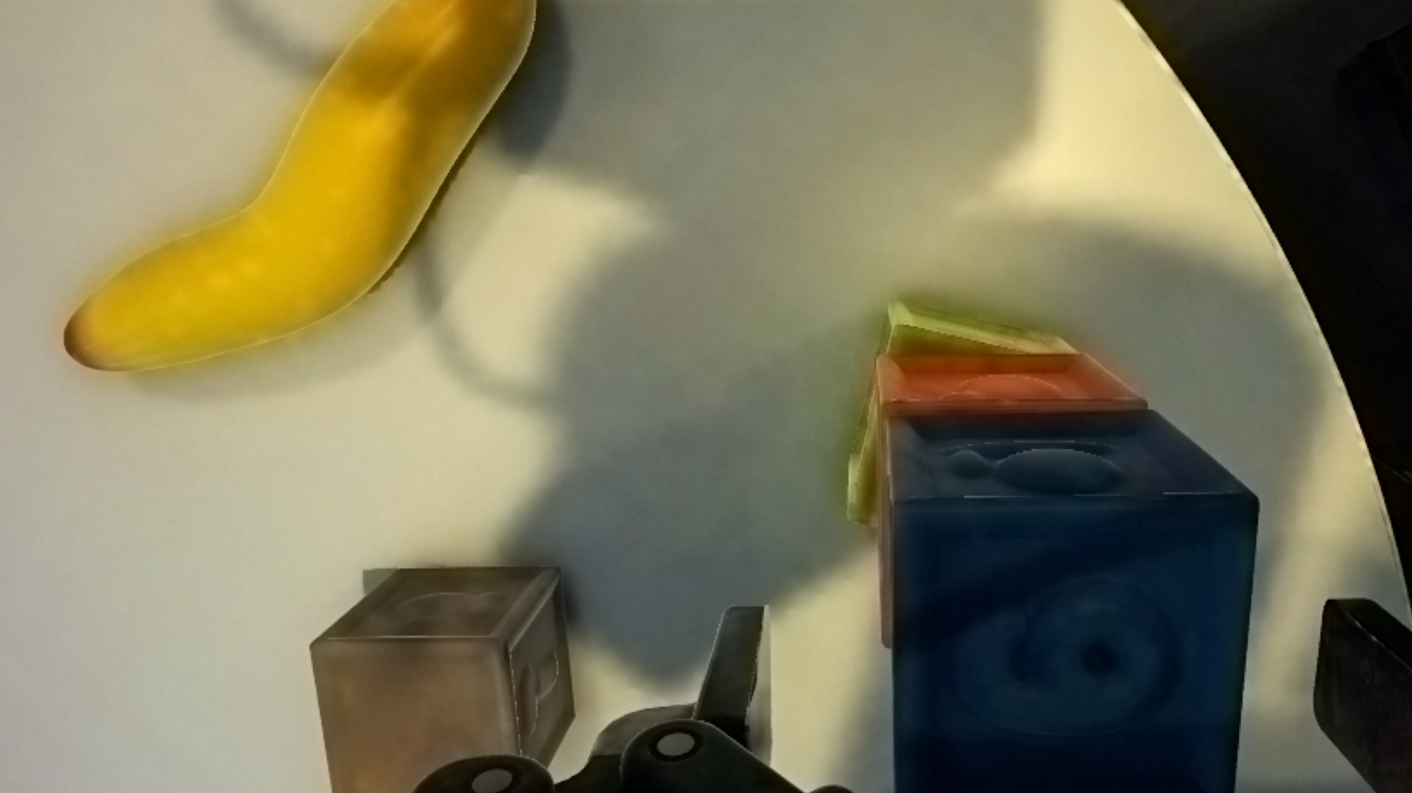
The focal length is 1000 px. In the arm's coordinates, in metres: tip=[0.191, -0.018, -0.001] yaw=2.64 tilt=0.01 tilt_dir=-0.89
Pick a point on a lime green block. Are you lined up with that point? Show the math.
Lime green block: at (920, 336)
Spot straight below the gripper: (1002, 549)
Offset right in the image ≈ -0.013 m
Offset up in the image ≈ 0.035 m
Image right, in the arm's axes = (cos(yaw), sin(yaw)) = (cos(2.64), sin(2.64)) = (-0.877, 0.481)
Image up, in the arm's axes = (-sin(yaw), cos(yaw)) = (-0.481, -0.877)
Move = offset right × image right + offset up × image up = -0.013 × (-0.877, 0.481) + 0.035 × (-0.481, -0.877) = (-0.005, -0.037) m
New position = tip + move = (0.191, -0.018) + (-0.005, -0.037) = (0.186, -0.055) m
Length of the move = √((-0.005)² + (-0.037)²) = 0.037 m
Lined up (within 0.02 m)? 0.037 ≥ 0.02, so no
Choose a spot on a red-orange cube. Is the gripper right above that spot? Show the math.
Red-orange cube: at (979, 380)
Spot straight below the gripper: (1002, 549)
Offset right in the image ≈ -0.001 m
Offset up in the image ≈ 0.028 m
Image right, in the arm's axes = (cos(yaw), sin(yaw)) = (cos(2.64), sin(2.64)) = (-0.877, 0.481)
Image up, in the arm's axes = (-sin(yaw), cos(yaw)) = (-0.481, -0.877)
Move = offset right × image right + offset up × image up = -0.001 × (-0.877, 0.481) + 0.028 × (-0.481, -0.877) = (-0.013, -0.025) m
New position = tip + move = (0.191, -0.018) + (-0.013, -0.025) = (0.178, -0.043) m
Length of the move = √((-0.013)² + (-0.025)²) = 0.028 m
Lined up (within 0.02 m)? 0.028 ≥ 0.02, so no
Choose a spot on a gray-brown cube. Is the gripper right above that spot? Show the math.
Gray-brown cube: at (507, 672)
Spot straight below the gripper: (1002, 549)
Offset right in the image ≈ -0.125 m
Offset up in the image ≈ -0.056 m
Image right, in the arm's axes = (cos(yaw), sin(yaw)) = (cos(2.64), sin(2.64)) = (-0.877, 0.481)
Image up, in the arm's axes = (-sin(yaw), cos(yaw)) = (-0.481, -0.877)
Move = offset right × image right + offset up × image up = -0.125 × (-0.877, 0.481) + (-0.056) × (-0.481, -0.877) = (0.137, -0.011) m
New position = tip + move = (0.191, -0.018) + (0.137, -0.011) = (0.328, -0.029) m
Length of the move = √(0.137² + (-0.011)²) = 0.137 m
Lined up (within 0.02 m)? 0.137 ≥ 0.02, so no
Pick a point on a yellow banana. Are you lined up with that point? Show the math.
Yellow banana: at (329, 215)
Spot straight below the gripper: (1002, 549)
Offset right in the image ≈ -0.165 m
Offset up in the image ≈ 0.066 m
Image right, in the arm's axes = (cos(yaw), sin(yaw)) = (cos(2.64), sin(2.64)) = (-0.877, 0.481)
Image up, in the arm's axes = (-sin(yaw), cos(yaw)) = (-0.481, -0.877)
Move = offset right × image right + offset up × image up = -0.165 × (-0.877, 0.481) + 0.066 × (-0.481, -0.877) = (0.113, -0.137) m
New position = tip + move = (0.191, -0.018) + (0.113, -0.137) = (0.304, -0.155) m
Length of the move = √(0.113² + (-0.137)²) = 0.178 m
Lined up (within 0.02 m)? 0.178 ≥ 0.02, so no
